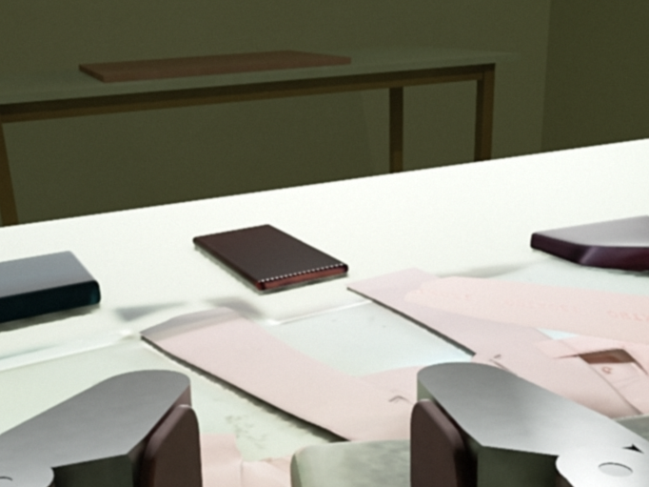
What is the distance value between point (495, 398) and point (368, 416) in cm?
23.9

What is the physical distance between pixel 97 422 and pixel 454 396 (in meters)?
0.07

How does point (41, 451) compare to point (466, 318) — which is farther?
point (466, 318)

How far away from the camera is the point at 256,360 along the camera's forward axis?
452mm

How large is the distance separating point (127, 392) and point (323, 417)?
0.771 feet

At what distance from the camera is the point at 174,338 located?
0.49 m

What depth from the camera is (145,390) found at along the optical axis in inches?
6.38

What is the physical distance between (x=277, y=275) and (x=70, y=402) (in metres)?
0.42

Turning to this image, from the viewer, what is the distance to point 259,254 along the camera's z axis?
24.66 inches

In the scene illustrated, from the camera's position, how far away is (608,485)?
0.373 feet

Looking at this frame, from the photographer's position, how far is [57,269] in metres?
0.58

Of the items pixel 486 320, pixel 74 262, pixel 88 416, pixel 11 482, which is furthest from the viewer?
pixel 74 262

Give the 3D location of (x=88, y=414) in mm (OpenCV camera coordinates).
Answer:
(-47, 34, 149)

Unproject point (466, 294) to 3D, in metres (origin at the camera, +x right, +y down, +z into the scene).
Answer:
(0.077, 0.028, 0.412)

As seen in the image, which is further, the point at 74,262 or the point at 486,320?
the point at 74,262

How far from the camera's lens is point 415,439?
6.35 inches

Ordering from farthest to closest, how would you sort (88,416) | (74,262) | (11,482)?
(74,262), (88,416), (11,482)

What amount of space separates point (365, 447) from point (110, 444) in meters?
0.16

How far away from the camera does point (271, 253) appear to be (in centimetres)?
62.8

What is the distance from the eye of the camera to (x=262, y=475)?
0.33m

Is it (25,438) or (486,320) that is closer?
(25,438)

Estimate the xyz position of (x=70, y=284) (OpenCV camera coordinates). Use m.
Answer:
(-0.183, 0.030, 0.542)
